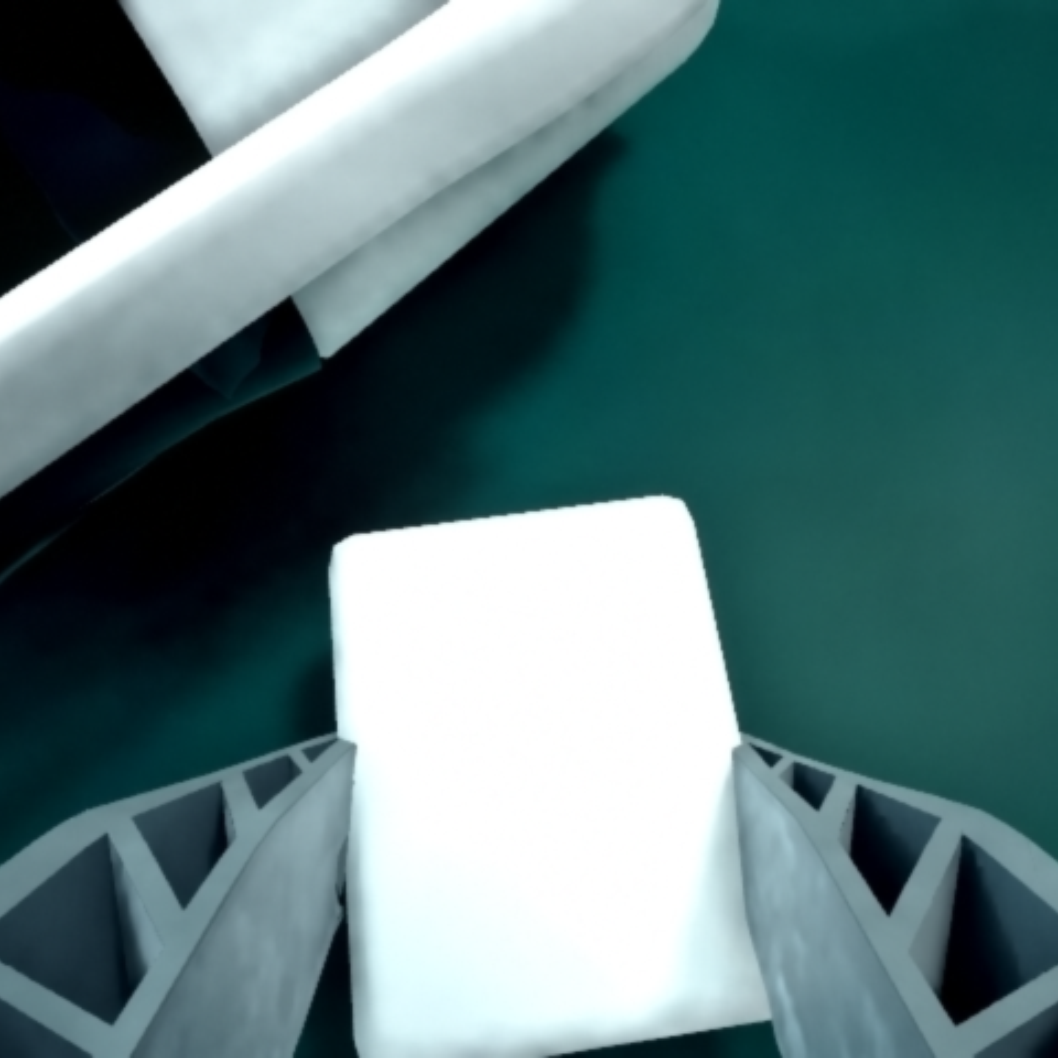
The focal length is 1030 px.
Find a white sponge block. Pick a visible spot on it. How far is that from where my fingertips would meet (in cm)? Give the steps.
Where the fingertips would meet: at (543, 739), depth ≈ 12.0 cm
White sponge block: at (589, 834), depth ≈ 10.3 cm
Forward = object depth - fingertip depth = 10.3 - 12.0 = -1.7 cm
Right of the fingertips ≈ 0.5 cm
Down from the fingertips ≈ 0.6 cm
Total distance = sqrt(forward^2 + right^2 + down^2) = sqrt((-1.7)^2 + 0.5^2 + 0.6^2) = 1.9 cm
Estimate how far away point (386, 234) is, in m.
0.105
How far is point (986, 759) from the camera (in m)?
0.133
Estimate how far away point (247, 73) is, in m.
0.081
